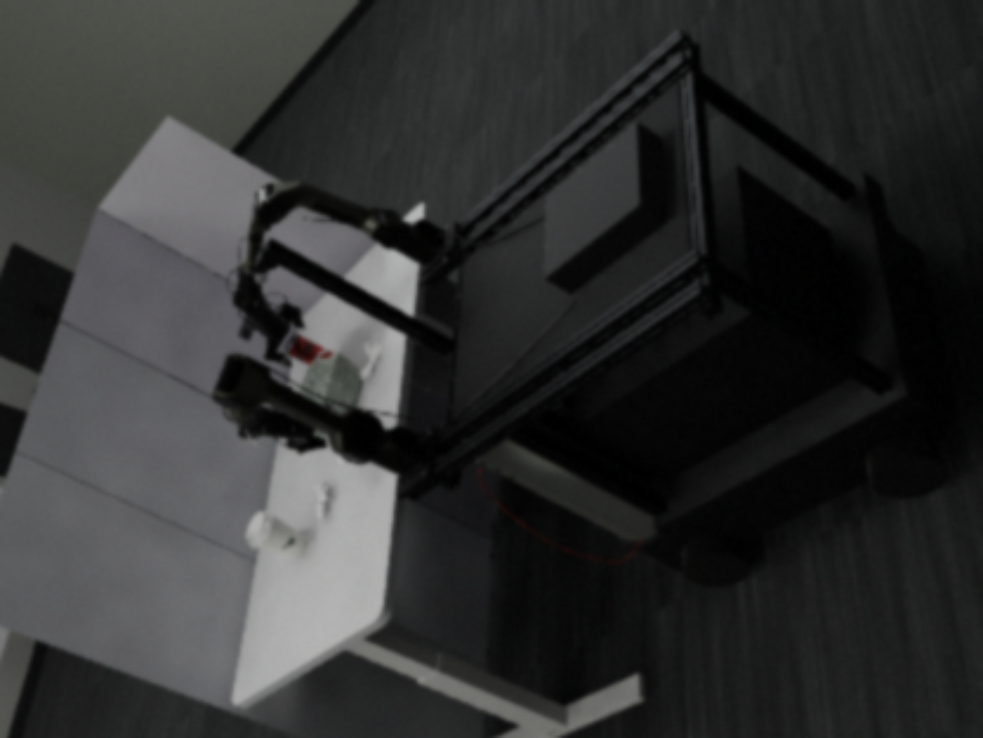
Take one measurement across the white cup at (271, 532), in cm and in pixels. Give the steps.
True span ≈ 14.5 cm
Edges: (247, 527), (308, 540)
Span in pixels = √((308 − 247)² + (540 − 527)²) = 62 px
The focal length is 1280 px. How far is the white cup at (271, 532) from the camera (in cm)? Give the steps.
Distance = focal length × true span ÷ span in pixels = 1280 × 14.5 ÷ 62 = 299.4 cm
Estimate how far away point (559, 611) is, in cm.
331.8
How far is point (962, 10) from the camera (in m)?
3.041
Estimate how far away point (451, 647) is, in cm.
342.2
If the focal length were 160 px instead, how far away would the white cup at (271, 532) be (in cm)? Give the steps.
Distance = focal length × true span ÷ span in pixels = 160 × 14.5 ÷ 62 = 37.4 cm
